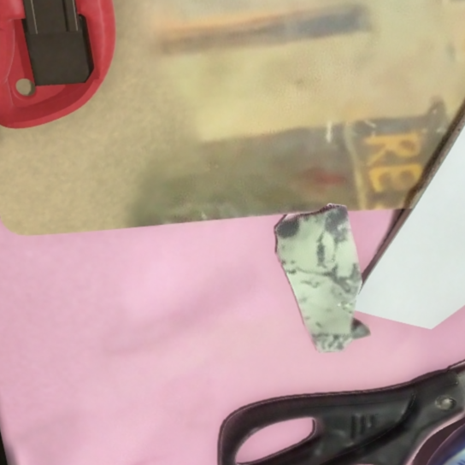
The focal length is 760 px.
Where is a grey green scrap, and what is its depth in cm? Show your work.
Pixel: (307, 239)
Endpoints: (292, 288), (360, 272)
Size in the image = sqrt((360 - 292)^2 + (288 - 272)^2) = 70 px
Real size ≈ 2.8 cm
Distance from the camera = focal length * real size / size in the image = 760 * 2.8 / 70 = 30.4 cm
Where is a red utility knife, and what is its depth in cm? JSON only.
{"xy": [36, 16], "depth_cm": 24.0}
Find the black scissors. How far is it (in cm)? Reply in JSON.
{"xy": [397, 440], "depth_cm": 34.3}
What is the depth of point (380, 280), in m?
0.305
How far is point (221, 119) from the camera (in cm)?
27.4
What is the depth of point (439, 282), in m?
0.304
